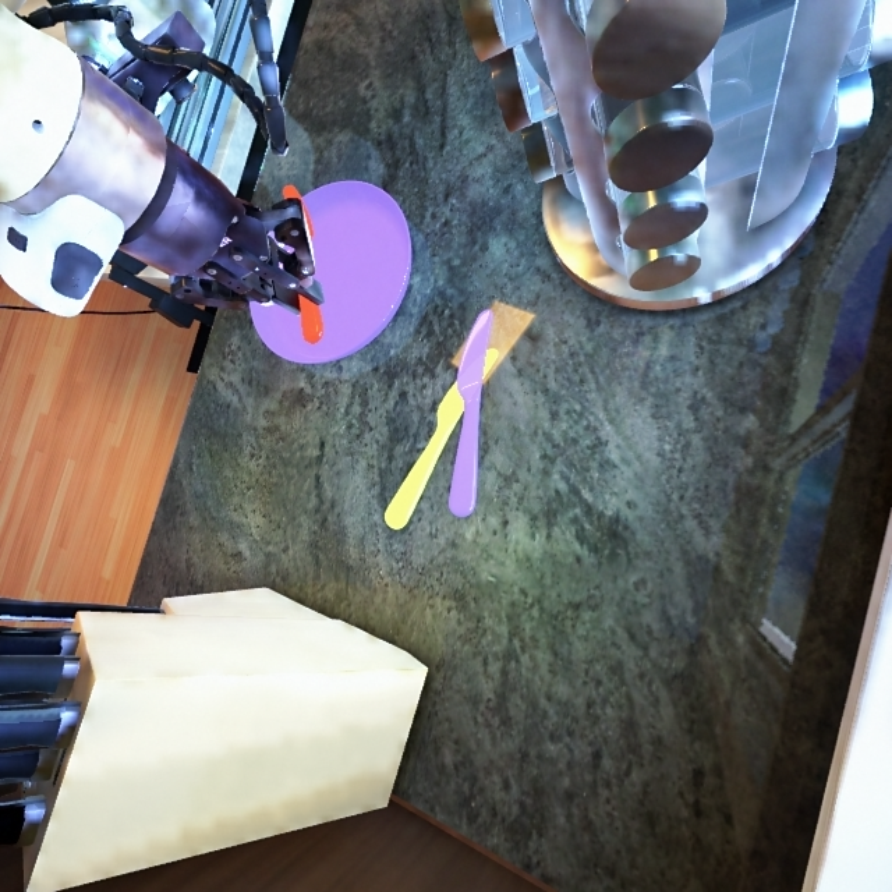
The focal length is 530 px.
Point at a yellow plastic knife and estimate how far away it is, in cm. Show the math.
Pixel: (435, 446)
Endpoints: (391, 526), (459, 393)
Size in the image = sqrt((459 - 391)^2 + (526 - 393)^2) = 149 px
Actual size: about 12.7 cm
Distance = focal length * actual size / size in the image = 530 * 12.7 / 149 = 45.2 cm
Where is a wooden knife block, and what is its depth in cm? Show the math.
Pixel: (293, 700)
Endpoints: (59, 752), (419, 695)
Size in the image = sqrt((419 - 59)^2 + (752 - 695)^2) = 364 px
Actual size: about 22.1 cm
Distance = focal length * actual size / size in the image = 530 * 22.1 / 364 = 32.2 cm
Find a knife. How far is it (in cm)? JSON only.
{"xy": [21, 682], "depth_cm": 26.8}
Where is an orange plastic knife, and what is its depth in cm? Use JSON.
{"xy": [311, 317], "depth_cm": 47.1}
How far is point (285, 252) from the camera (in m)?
0.428
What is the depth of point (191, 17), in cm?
65.1
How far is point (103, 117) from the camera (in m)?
0.268
